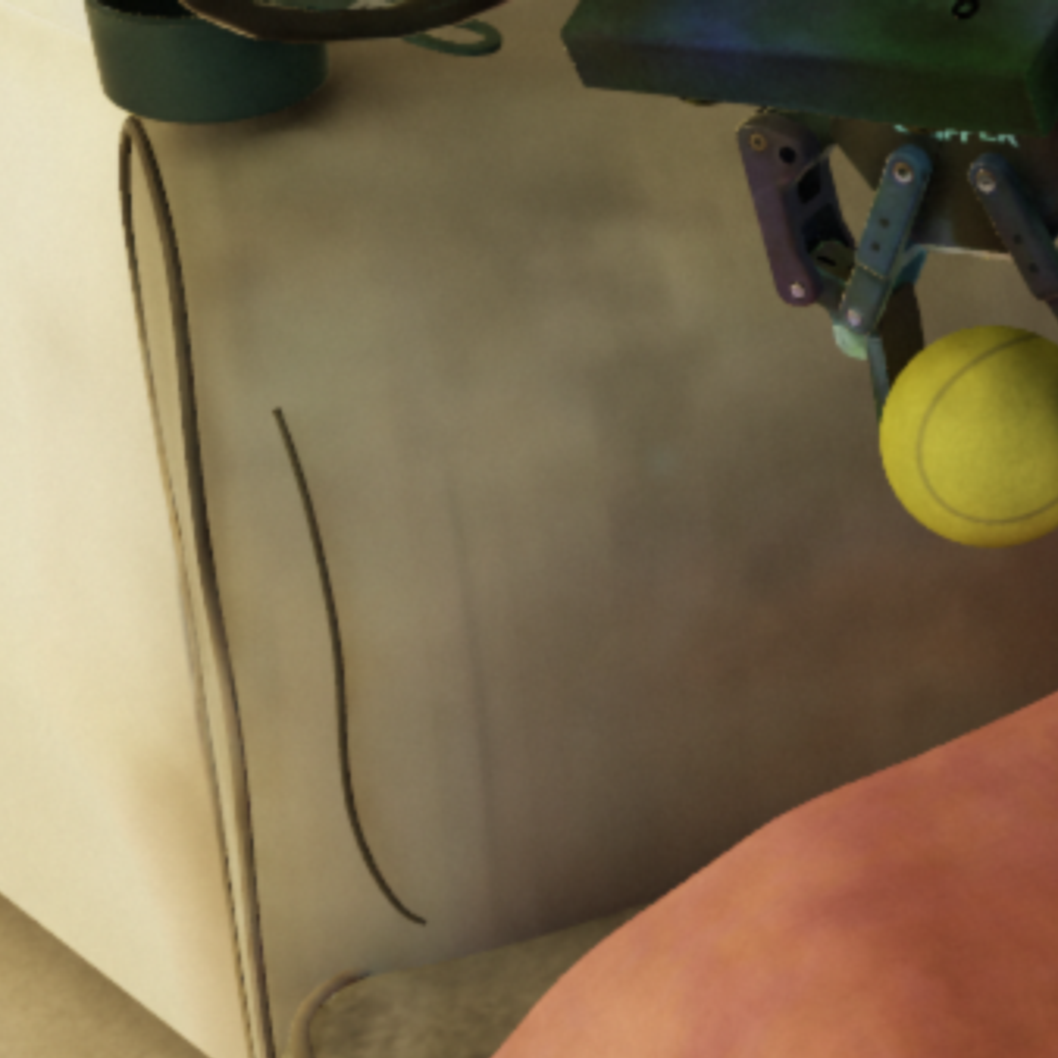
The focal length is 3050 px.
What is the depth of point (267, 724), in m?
1.074
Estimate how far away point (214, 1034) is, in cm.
160.7
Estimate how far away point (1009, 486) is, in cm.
86.4
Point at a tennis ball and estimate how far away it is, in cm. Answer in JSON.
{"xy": [956, 442], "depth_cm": 86.4}
